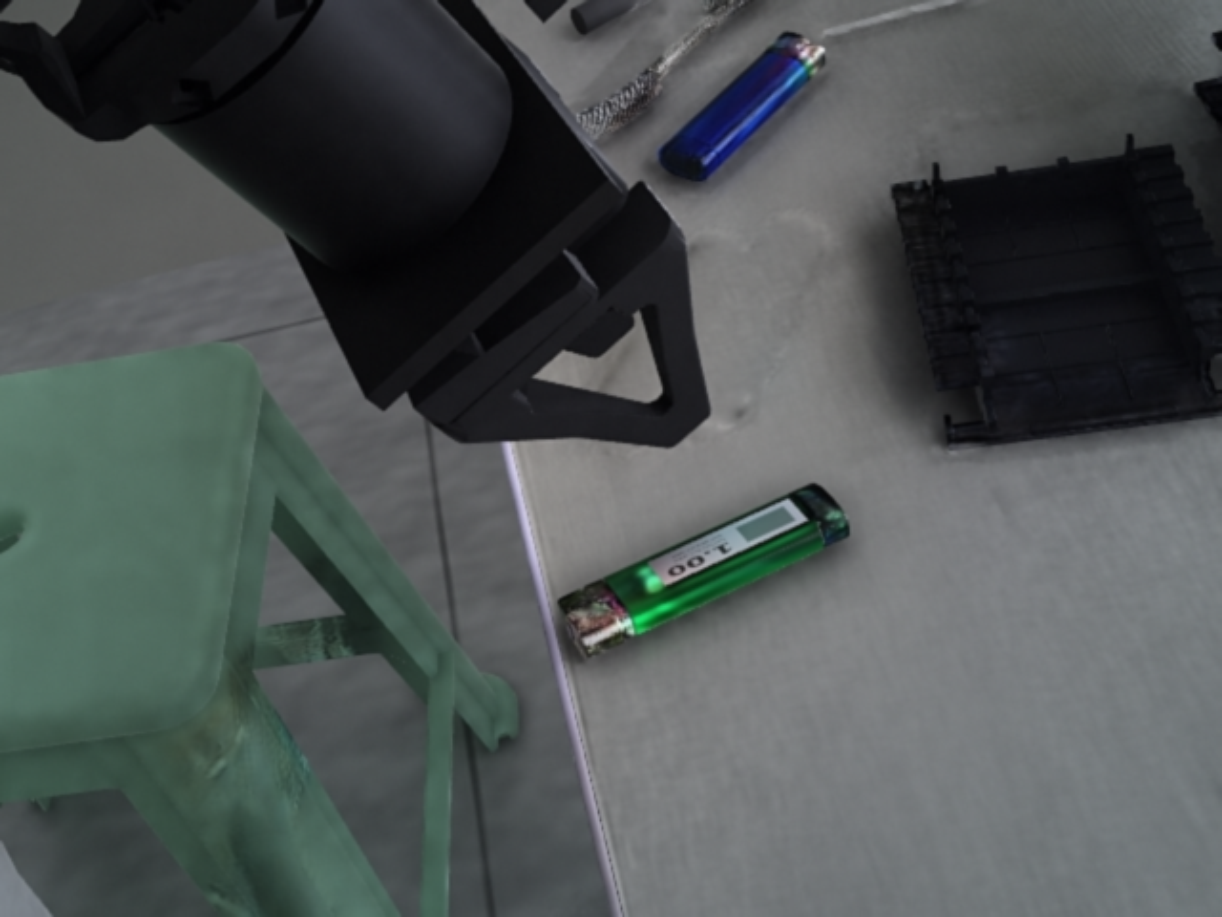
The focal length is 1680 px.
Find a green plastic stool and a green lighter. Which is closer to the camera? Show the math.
Green plastic stool: at (96, 654), depth ≈ 86.5 cm
Green lighter: at (659, 595), depth ≈ 47.0 cm
Depths: 47.0 < 86.5
Closer: green lighter
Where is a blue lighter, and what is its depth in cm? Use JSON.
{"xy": [774, 69], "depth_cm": 64.0}
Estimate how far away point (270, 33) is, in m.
0.298
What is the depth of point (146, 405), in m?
0.997
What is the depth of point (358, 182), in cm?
32.8
